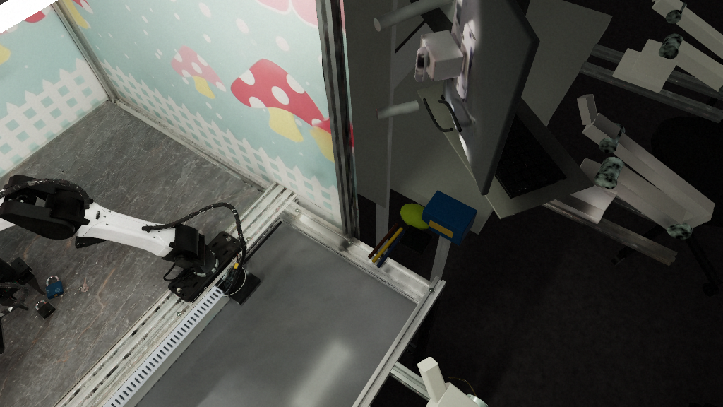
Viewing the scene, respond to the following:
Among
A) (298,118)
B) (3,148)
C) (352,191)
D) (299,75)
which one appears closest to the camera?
(299,75)

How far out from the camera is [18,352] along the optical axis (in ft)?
3.638

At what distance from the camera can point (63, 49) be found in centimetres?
143.0

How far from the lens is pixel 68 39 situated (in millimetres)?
1430

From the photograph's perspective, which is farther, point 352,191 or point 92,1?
point 92,1

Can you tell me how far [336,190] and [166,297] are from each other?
514 mm

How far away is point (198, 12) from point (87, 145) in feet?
2.545

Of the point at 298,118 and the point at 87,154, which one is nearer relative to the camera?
the point at 298,118

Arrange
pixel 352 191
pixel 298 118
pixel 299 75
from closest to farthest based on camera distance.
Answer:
pixel 299 75, pixel 298 118, pixel 352 191

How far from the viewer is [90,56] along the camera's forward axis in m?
1.488

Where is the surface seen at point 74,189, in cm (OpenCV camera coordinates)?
(-58.7, -2.8, 95.0)

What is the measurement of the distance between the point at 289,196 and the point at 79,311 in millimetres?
605

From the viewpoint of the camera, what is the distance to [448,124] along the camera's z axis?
0.963 meters

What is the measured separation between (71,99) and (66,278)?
25.46 inches

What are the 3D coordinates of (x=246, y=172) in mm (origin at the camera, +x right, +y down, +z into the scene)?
(-357, -95, 1435)

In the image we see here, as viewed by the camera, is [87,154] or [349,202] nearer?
[349,202]

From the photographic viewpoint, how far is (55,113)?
59.26 inches

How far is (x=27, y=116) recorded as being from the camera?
1439 millimetres

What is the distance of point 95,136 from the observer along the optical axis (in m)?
1.497

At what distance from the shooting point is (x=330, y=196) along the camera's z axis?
1.230m

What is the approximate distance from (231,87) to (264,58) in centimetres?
20.5

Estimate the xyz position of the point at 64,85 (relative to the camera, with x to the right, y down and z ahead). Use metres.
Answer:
(-0.951, -0.377, 1.488)

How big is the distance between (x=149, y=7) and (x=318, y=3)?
0.566 metres
